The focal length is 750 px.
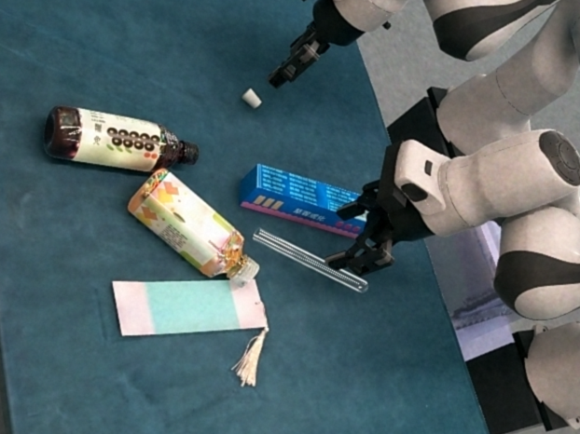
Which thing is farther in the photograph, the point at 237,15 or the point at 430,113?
the point at 430,113

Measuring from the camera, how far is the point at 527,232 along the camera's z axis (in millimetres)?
860

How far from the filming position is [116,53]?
3.560 ft

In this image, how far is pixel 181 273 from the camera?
98.3 centimetres

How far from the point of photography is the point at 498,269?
2.837ft

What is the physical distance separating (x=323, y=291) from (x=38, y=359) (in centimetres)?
42.6

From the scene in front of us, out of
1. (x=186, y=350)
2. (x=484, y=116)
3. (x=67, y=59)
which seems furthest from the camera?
(x=484, y=116)

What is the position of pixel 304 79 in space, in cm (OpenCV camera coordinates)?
(2.5, -23.4, 128.8)

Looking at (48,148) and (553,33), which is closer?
(48,148)

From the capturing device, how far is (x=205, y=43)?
119.5cm

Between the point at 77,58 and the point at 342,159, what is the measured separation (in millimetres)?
450

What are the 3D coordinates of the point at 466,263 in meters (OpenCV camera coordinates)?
(0.322, 0.084, 1.369)

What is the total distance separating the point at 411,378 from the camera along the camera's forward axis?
112.4 centimetres

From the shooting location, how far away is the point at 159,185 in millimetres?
956

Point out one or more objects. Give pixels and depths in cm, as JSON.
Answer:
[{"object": "dark brown bottle", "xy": [103, 140], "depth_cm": 93.7}, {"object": "juice bottle", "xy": [179, 216], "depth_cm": 95.2}, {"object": "clear glass tube", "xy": [295, 255], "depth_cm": 108.2}]

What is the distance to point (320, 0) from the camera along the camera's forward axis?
1008mm

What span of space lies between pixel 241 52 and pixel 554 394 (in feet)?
2.50

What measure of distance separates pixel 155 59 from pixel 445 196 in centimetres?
49.8
